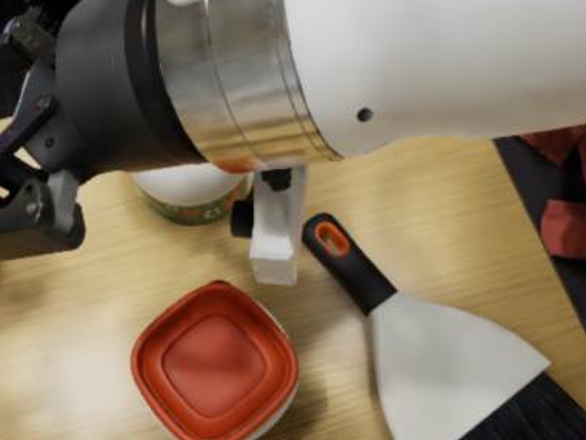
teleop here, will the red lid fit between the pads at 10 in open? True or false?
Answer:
True.
